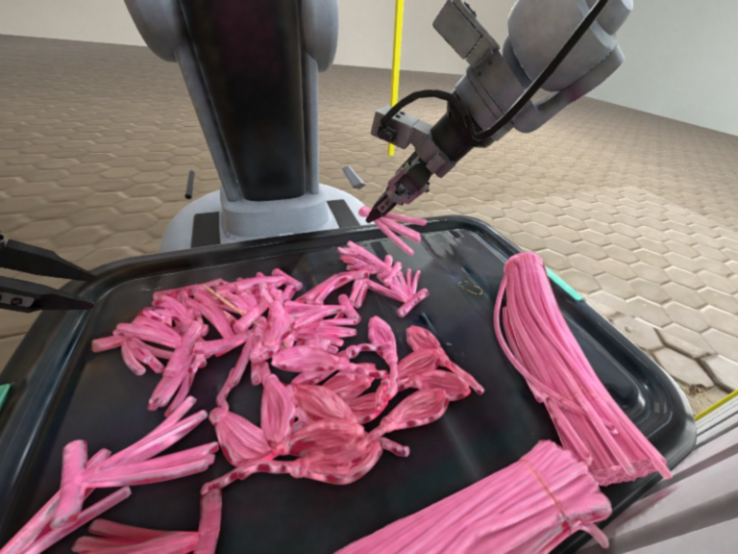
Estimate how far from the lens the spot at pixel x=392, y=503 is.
243 millimetres
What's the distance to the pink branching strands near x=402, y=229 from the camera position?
419 millimetres
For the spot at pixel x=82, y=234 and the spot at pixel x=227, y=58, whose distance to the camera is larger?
the spot at pixel x=82, y=234
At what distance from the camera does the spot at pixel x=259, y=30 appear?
460 millimetres
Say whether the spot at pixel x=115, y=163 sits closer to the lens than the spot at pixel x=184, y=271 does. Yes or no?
no
